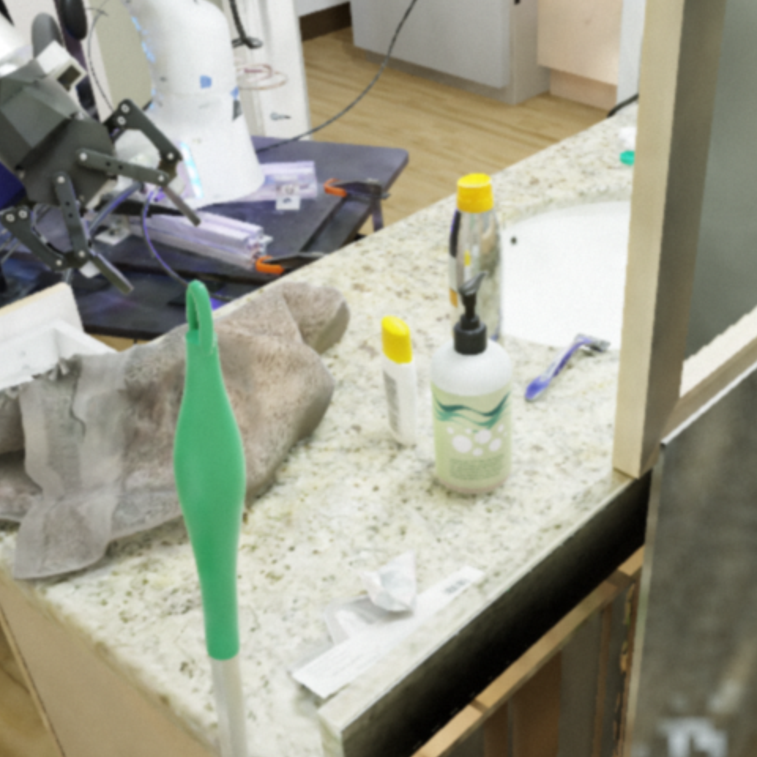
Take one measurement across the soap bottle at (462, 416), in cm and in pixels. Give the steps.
Actual size ≈ 6.6 cm
Edges: (432, 416), (512, 416)
Apparent size = 512 - 432 = 80 px
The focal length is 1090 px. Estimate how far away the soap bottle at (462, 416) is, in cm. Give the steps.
Distance from the camera = focal length · actual size / apparent size = 1090 · 6.6 / 80 = 89.9 cm
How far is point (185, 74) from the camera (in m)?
1.385
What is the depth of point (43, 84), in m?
0.828
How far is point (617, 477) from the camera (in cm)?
82.8
